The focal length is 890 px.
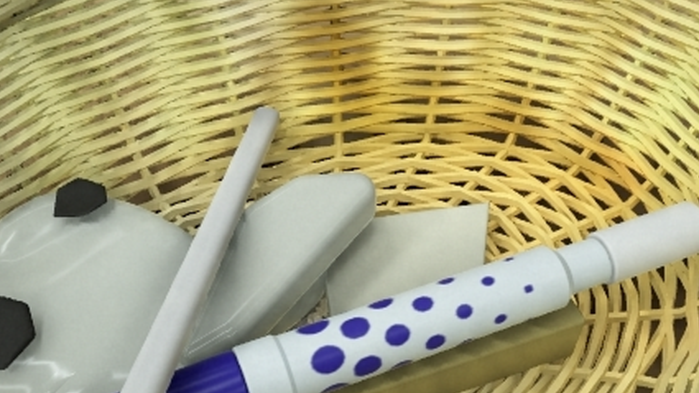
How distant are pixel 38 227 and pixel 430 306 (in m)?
0.094

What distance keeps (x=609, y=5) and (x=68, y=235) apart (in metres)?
0.144

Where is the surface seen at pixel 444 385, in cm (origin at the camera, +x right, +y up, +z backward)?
(2.0, -4.1, -19.3)

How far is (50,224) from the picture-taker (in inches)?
8.10

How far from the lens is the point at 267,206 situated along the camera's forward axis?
0.672 ft

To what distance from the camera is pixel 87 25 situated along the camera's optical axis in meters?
0.208

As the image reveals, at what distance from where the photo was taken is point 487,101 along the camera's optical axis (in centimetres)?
24.6

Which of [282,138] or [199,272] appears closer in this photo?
[199,272]

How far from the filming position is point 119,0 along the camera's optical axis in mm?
209

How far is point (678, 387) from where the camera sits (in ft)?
0.641

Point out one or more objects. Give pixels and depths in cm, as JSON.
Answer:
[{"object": "polka dot marker", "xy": [421, 311], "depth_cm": 17.9}]

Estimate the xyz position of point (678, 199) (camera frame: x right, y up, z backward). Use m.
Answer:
(0.082, -0.001, -0.226)

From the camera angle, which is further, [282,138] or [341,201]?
[282,138]

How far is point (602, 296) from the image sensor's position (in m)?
0.216

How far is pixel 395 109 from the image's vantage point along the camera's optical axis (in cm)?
24.7

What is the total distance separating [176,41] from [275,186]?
0.150 ft

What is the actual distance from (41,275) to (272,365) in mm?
62
